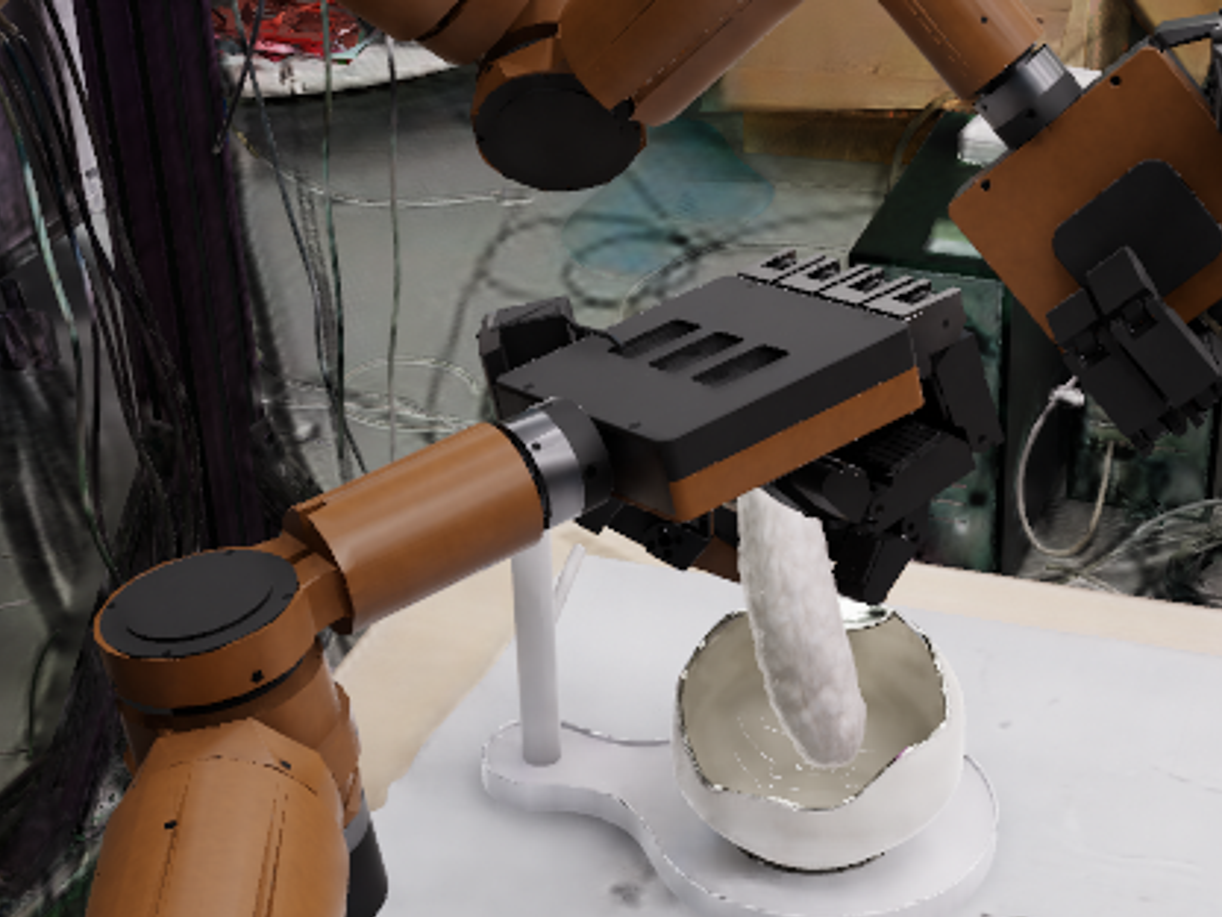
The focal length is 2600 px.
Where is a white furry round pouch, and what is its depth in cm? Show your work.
Location: (829, 700)
Edge pixels: (754, 637), (843, 617)
Span in the image = sqrt((843 - 754)^2 + (637 - 617)^2) = 91 px
Actual span: about 3.8 cm
Distance = focal length * actual span / span in the image = 2600 * 3.8 / 91 = 108.6 cm
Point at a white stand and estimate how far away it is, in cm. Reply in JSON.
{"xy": [536, 777], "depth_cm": 128.4}
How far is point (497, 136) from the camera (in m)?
1.45
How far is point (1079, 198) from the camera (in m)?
1.25
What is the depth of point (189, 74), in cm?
215.5
